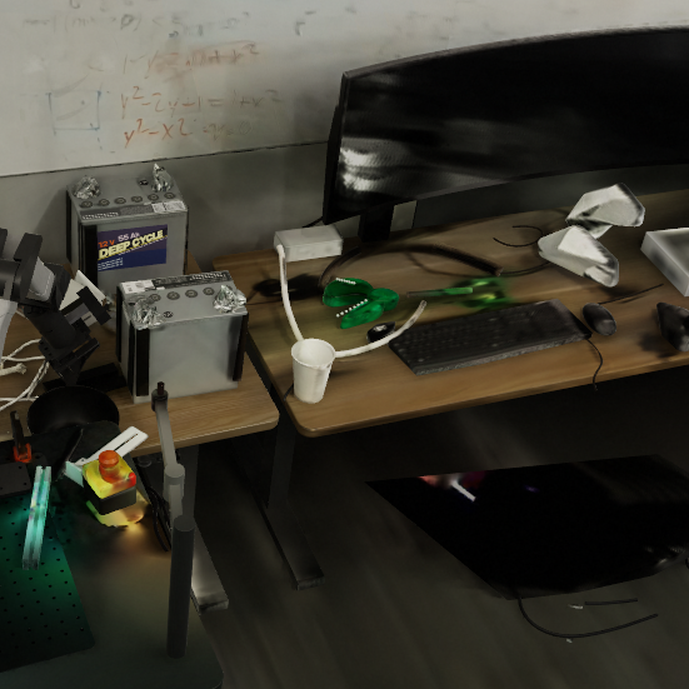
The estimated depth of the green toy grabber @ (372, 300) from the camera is 2.9 m.
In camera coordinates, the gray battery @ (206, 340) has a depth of 2.6 m.
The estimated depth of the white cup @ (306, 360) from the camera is 2.7 m.
